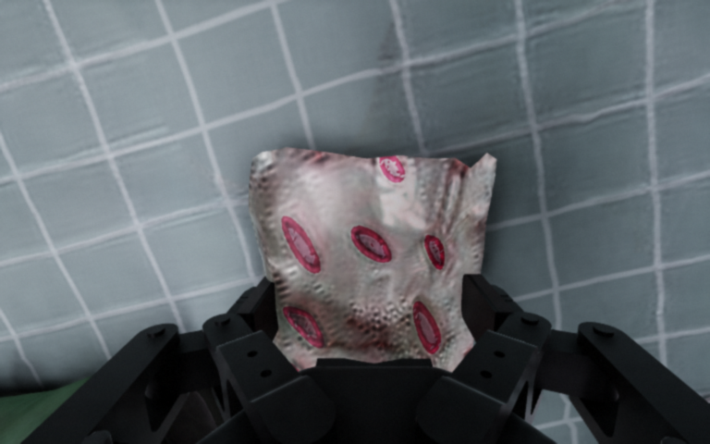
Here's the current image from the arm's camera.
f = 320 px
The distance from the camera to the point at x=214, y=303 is 16.7 centimeters.
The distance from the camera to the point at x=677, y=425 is 6.2 centimeters.
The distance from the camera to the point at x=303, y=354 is 14.2 centimeters.
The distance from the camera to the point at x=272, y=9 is 13.5 centimeters.
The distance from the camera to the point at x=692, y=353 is 16.1 centimeters.
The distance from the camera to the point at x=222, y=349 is 8.2 centimeters.
